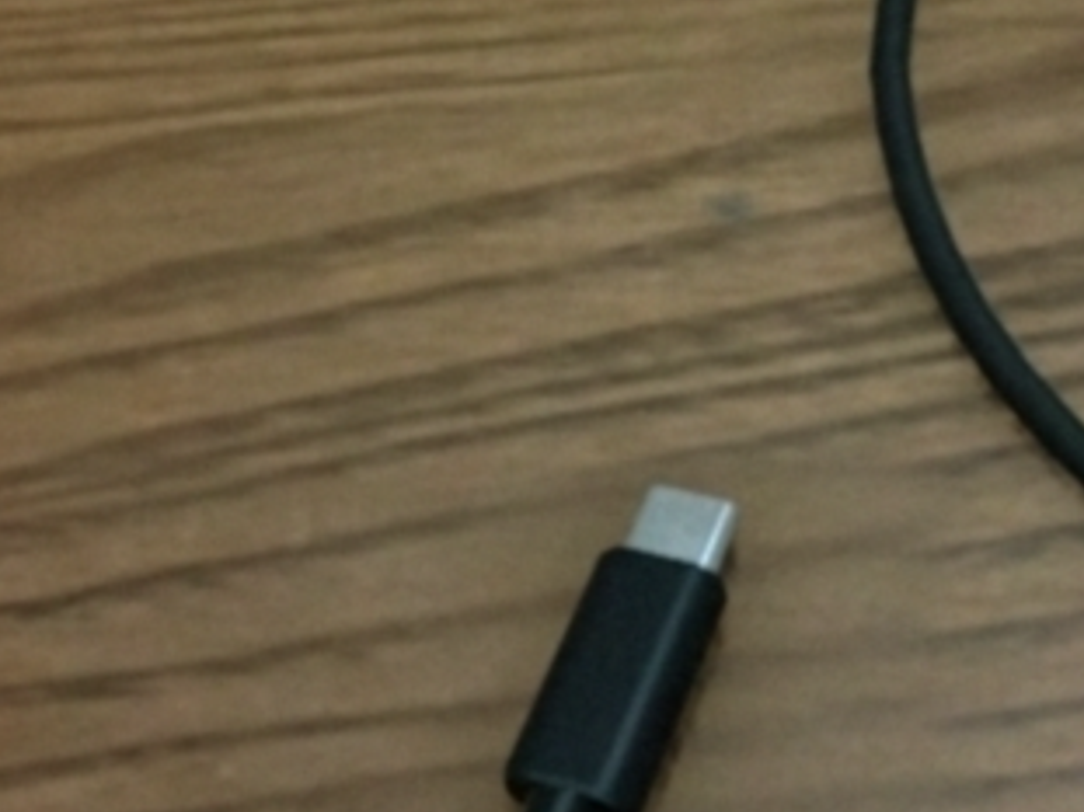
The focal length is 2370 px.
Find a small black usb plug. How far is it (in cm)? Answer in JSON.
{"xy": [653, 604], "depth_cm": 19.1}
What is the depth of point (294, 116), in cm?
24.3
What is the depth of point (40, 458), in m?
0.218
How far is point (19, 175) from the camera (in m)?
0.242
